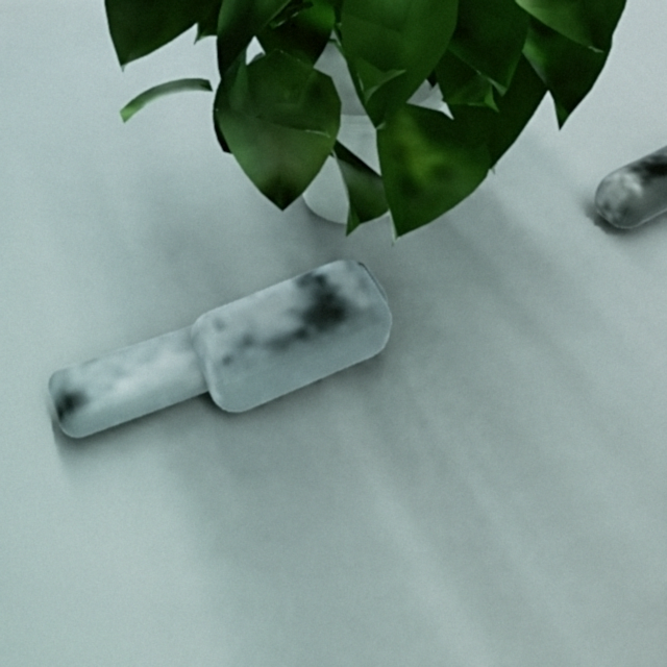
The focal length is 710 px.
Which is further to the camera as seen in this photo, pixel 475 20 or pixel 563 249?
pixel 563 249

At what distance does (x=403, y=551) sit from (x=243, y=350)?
0.405 feet

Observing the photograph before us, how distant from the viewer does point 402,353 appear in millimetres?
402

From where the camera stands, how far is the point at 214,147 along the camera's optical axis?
0.51 m

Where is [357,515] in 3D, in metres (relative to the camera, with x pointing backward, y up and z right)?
(-0.341, -0.087, 0.012)

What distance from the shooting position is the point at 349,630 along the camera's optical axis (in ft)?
1.01

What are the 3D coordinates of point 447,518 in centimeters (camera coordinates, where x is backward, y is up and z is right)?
(-34.2, -8.9, 5.5)

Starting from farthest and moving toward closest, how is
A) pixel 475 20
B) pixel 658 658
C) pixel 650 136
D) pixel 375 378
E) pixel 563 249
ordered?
1. pixel 650 136
2. pixel 563 249
3. pixel 375 378
4. pixel 658 658
5. pixel 475 20

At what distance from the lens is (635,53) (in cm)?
60.7

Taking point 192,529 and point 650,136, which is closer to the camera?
point 192,529

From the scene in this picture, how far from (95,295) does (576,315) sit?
28.7 cm

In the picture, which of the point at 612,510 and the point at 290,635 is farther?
the point at 612,510

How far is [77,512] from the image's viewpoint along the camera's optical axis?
13.33 inches

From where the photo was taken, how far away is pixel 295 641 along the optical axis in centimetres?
30.5

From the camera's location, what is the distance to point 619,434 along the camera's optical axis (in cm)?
37.3

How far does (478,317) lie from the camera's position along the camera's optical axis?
0.42m

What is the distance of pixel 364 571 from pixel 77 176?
33.2 centimetres

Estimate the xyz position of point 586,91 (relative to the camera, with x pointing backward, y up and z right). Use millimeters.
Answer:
(-218, 75, 78)

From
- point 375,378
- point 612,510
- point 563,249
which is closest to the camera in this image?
point 612,510

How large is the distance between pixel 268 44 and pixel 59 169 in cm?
28.6

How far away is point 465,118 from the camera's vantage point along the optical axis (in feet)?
0.86

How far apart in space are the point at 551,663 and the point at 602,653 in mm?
23

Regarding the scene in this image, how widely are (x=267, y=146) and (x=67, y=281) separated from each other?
0.21 m
